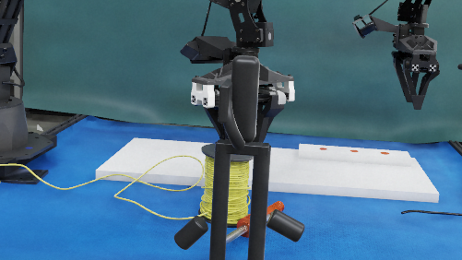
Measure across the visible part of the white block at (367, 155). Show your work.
Real size ≈ 21.7 cm
Opposite edges: (298, 151), (411, 159)
Size in the image = √((411 - 298)² + (159 - 151)²) = 113 px
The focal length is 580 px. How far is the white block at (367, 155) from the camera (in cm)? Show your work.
Depth = focal length · real size / size in the image = 580 · 21.7 / 113 = 111.4 cm
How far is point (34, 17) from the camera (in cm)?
133.7
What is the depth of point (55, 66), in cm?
135.2
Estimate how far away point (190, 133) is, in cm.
131.1
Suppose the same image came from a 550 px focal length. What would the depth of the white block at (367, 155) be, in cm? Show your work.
Depth = focal length · real size / size in the image = 550 · 21.7 / 113 = 105.6 cm
